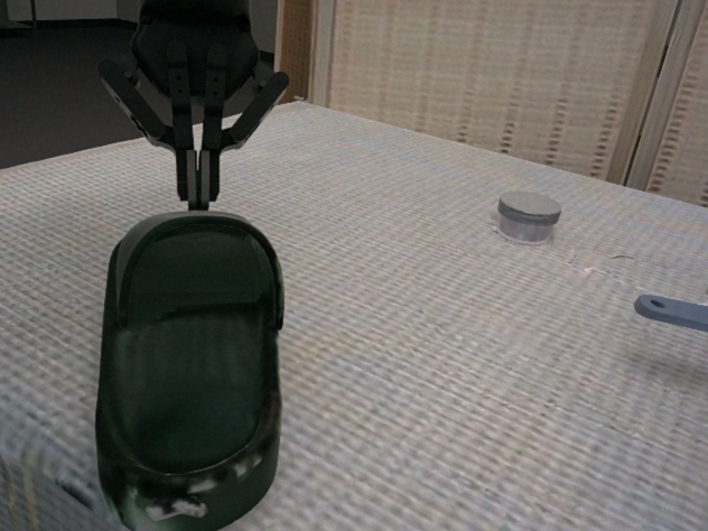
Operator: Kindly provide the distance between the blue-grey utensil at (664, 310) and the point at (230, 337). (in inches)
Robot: 11.1 in
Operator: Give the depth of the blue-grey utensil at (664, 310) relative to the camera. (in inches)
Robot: 16.7 in
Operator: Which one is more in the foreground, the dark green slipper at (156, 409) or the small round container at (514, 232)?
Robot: the dark green slipper
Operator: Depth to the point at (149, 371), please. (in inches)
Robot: 13.5 in
